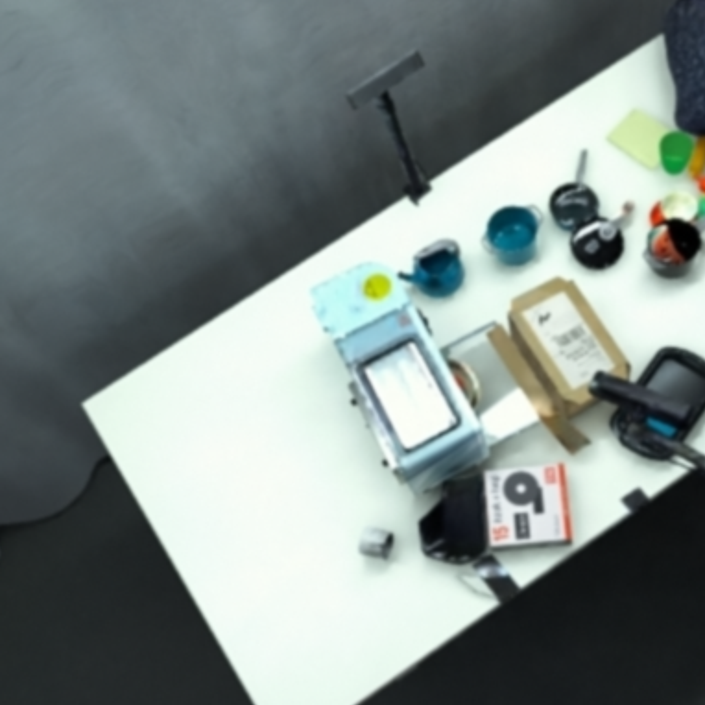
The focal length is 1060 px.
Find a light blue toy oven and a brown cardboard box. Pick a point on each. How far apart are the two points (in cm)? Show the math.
Light blue toy oven: at (442, 421), depth ≈ 206.9 cm
Brown cardboard box: at (569, 323), depth ≈ 220.6 cm
Gap across the image ≈ 33.0 cm
Depth gap = 220.6 - 206.9 = 13.7 cm
Straight-line distance = sqrt(gap across the image^2 + depth gap^2) = sqrt(33.0^2 + 13.7^2) = 35.7 cm
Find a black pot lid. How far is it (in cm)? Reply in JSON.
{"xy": [598, 238], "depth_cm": 236.1}
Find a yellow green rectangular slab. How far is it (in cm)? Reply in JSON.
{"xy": [643, 146], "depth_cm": 246.2}
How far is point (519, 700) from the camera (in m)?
2.815
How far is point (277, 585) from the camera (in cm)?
219.2
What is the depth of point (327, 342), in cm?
237.5
